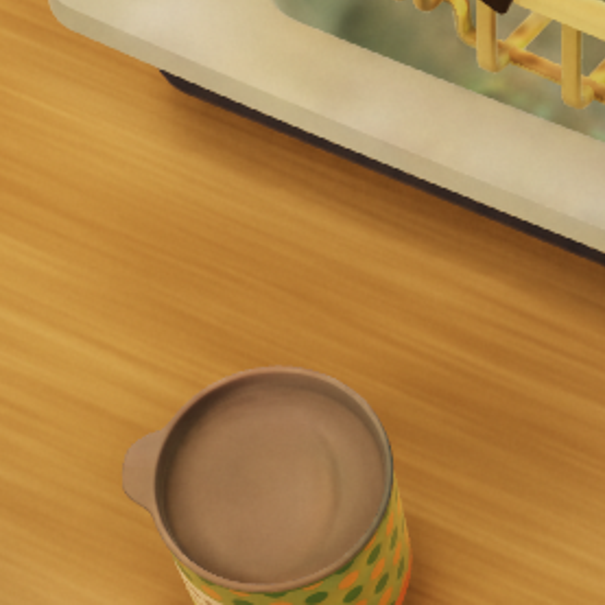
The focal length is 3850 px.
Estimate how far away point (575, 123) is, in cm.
106.4
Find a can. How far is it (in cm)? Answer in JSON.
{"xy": [317, 501], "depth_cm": 99.3}
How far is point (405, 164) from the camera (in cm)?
100.8
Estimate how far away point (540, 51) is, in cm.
107.7
